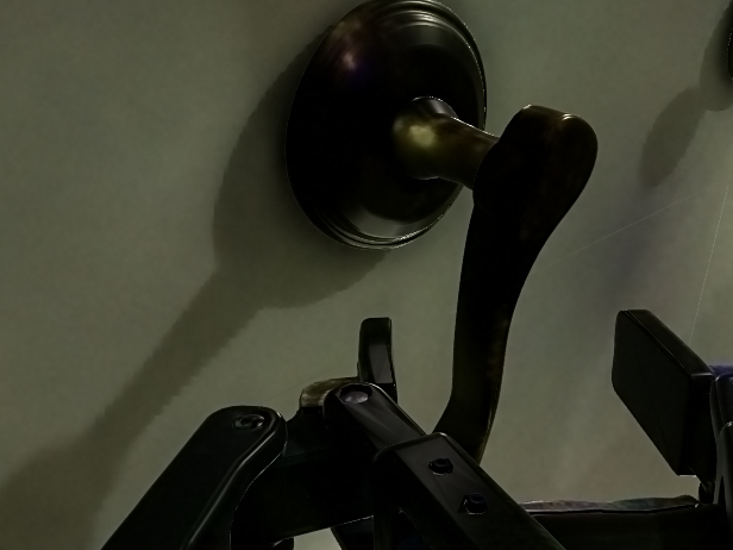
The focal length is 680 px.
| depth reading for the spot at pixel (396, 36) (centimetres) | 15.8 |
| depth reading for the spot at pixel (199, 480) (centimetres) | 10.1 |
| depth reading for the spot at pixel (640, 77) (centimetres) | 24.3 |
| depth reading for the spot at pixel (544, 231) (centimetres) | 14.4 |
